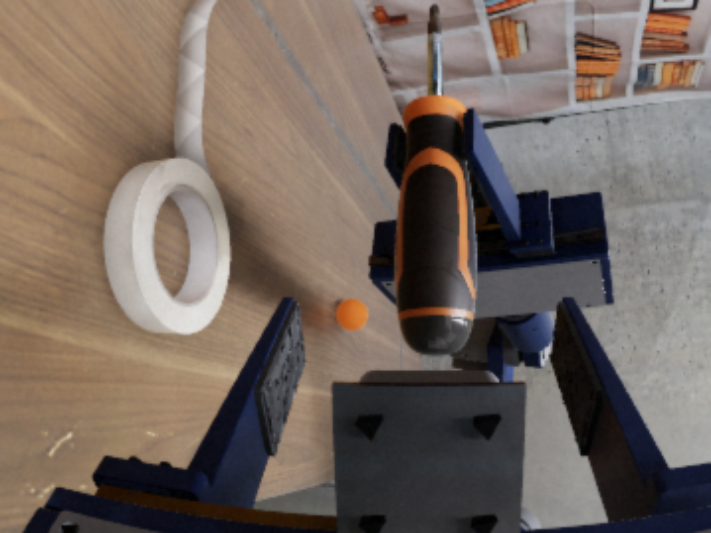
**Need to align with the spot at <72, 319>: what's my horizontal and vertical correction?
A) left: 0.20 metres; down: 0.04 metres B) left: 0.20 metres; up: 0.04 metres C) right: 0.20 metres; up: 0.04 metres D) right: 0.20 metres; down: 0.04 metres**
A)

**Need to align with the white masking tape near <157, 181>: what's my horizontal and vertical correction?
A) right: 0.17 metres; up: 0.02 metres B) left: 0.17 metres; up: 0.02 metres**
B)

**Need to align with the spot at <454, 121>: what's my horizontal and vertical correction?
A) right: 0.01 metres; down: 0.06 metres B) right: 0.01 metres; up: 0.06 metres**
B)

**How deep is the white masking tape near <157, 181> relative to the fingertips, in the gripper's pointing direction?
A) 0.08 metres B) 0.14 metres**
B)

